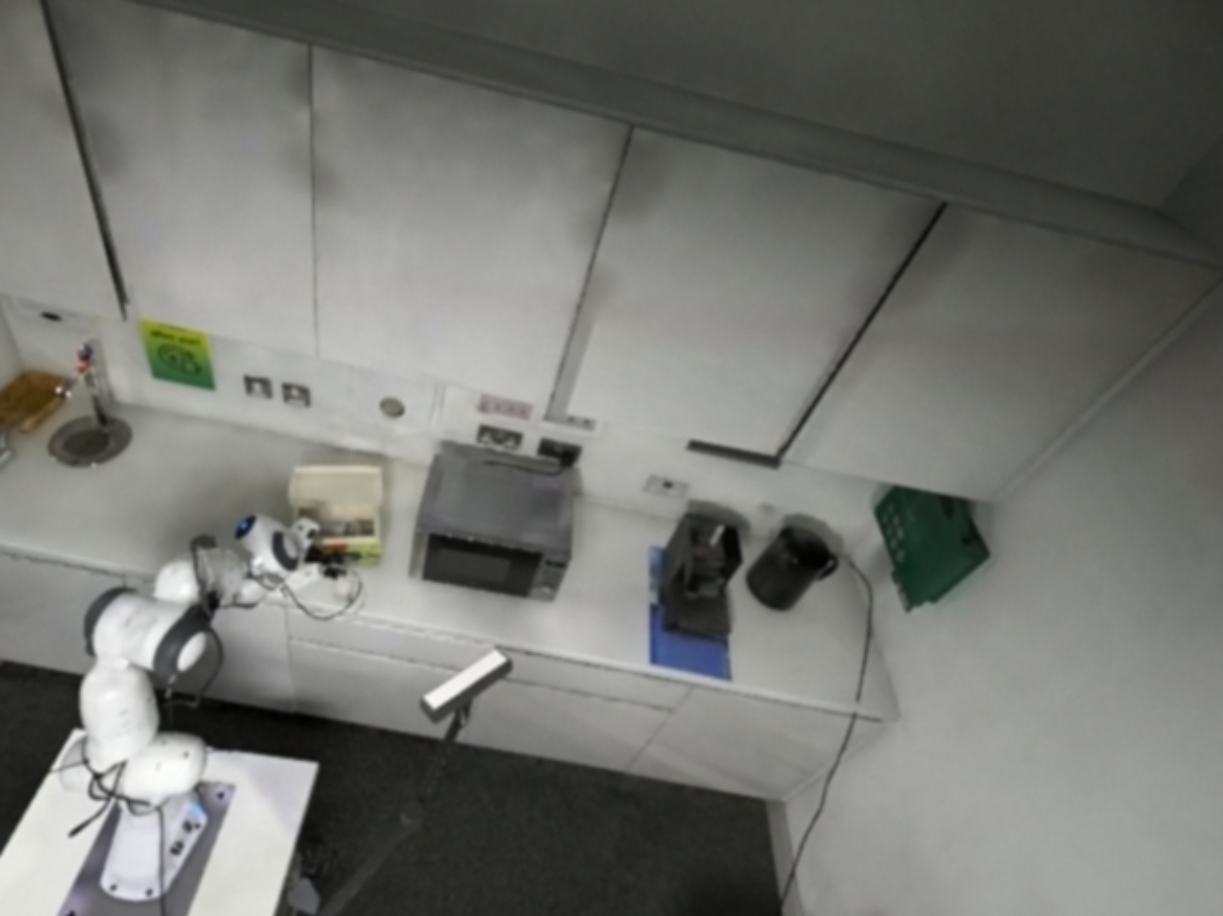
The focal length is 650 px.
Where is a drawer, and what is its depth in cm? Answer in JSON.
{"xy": [531, 662], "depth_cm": 191.7}
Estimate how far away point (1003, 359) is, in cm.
143.3
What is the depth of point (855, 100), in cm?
139.4
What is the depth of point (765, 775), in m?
2.281
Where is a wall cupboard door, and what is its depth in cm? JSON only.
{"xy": [422, 227], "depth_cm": 136.4}
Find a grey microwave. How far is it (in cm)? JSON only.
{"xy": [526, 518], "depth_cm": 186.0}
